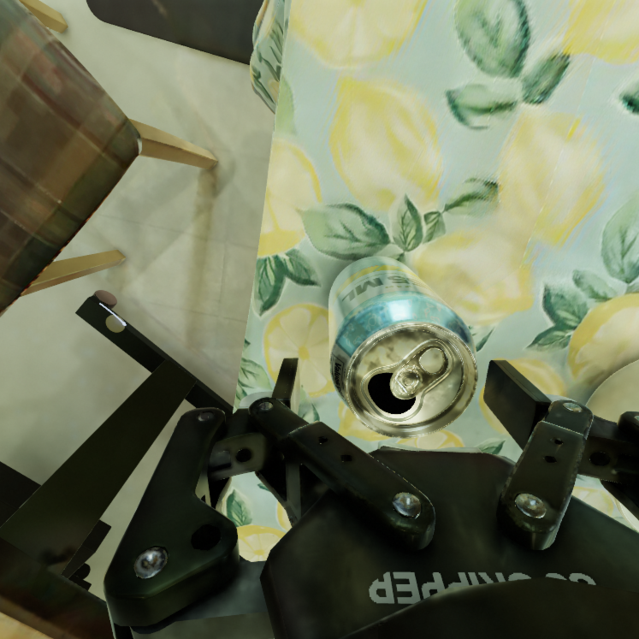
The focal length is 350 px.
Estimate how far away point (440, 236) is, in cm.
23.7
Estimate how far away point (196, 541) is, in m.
0.07
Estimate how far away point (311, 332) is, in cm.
26.5
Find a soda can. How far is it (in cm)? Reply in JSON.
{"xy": [399, 335], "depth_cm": 13.9}
